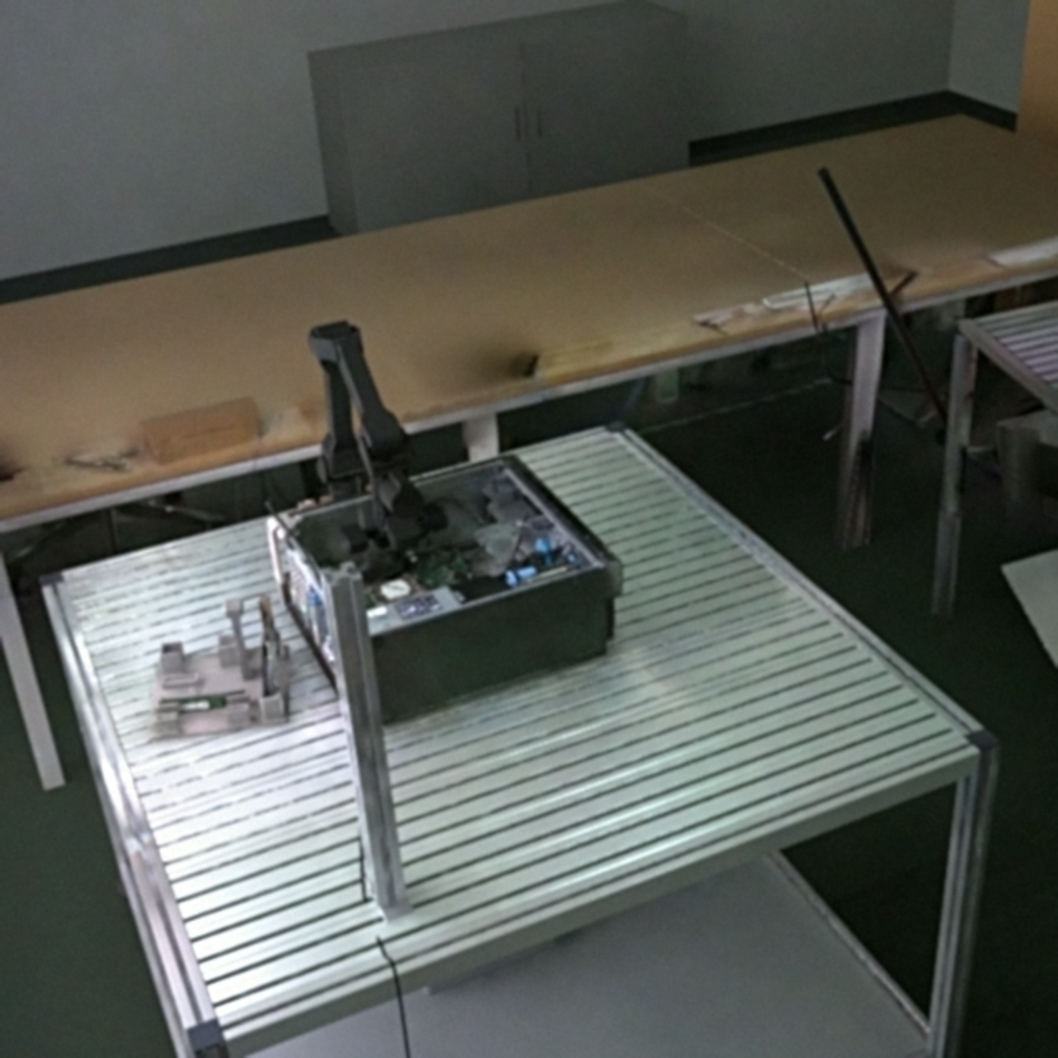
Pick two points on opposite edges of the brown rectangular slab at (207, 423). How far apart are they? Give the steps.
True size ≈ 25.9 cm
Edge pixels: (147, 438), (259, 411)
Size in pixels = √((259 − 147)² + (438 − 411)²) = 115 px
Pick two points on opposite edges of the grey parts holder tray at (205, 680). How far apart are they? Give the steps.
True size ≈ 21.8 cm
Edge pixels: (155, 675), (289, 657)
Size in pixels = √((289 − 155)² + (675 − 657)²) = 135 px
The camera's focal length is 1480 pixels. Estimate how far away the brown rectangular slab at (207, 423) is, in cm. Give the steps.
Depth = focal length × true size ÷ size in pixels = 1480 × 25.9 ÷ 115 = 333.3 cm
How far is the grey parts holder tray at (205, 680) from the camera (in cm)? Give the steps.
Depth = focal length × true size ÷ size in pixels = 1480 × 21.8 ÷ 135 = 239.0 cm
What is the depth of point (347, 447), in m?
2.73
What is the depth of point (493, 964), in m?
2.73
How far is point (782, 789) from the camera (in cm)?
211.4
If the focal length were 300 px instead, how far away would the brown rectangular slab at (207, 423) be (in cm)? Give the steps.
Depth = focal length × true size ÷ size in pixels = 300 × 25.9 ÷ 115 = 67.6 cm
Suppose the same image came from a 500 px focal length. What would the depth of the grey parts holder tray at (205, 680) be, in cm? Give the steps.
Depth = focal length × true size ÷ size in pixels = 500 × 21.8 ÷ 135 = 80.7 cm
